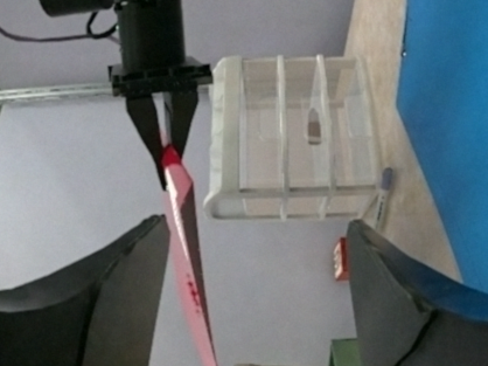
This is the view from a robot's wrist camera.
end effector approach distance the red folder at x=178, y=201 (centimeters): 4
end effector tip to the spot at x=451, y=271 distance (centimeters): 27
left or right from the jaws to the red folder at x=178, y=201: left
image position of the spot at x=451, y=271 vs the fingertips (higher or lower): lower
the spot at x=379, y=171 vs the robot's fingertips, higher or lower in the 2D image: higher
